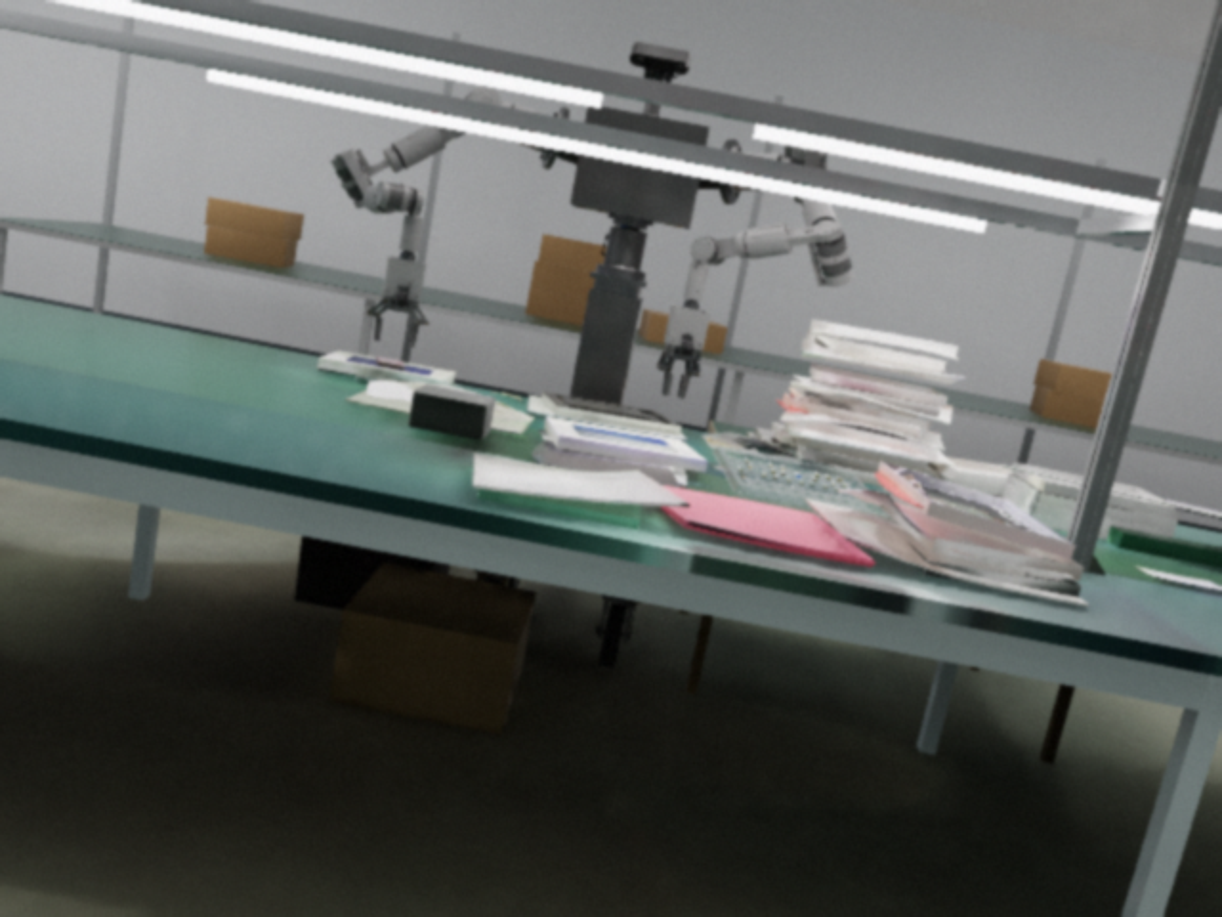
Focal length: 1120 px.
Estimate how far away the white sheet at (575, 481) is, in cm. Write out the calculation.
Actual span ≈ 31.8 cm
Endpoints: (473, 471), (670, 492)
Span in pixels = √((670 − 473)² + (492 − 471)²) = 198 px
Depth = focal length × actual span / span in pixels = 1120 × 31.8 / 198 = 179.9 cm
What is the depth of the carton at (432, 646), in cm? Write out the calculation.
Actual span ≈ 42.2 cm
Endpoints: (340, 628), (522, 664)
Span in pixels = √((522 − 340)² + (664 − 628)²) = 186 px
Depth = focal length × actual span / span in pixels = 1120 × 42.2 / 186 = 254.1 cm
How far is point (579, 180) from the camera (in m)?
2.935
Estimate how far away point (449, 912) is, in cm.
186.1
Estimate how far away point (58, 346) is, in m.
2.326
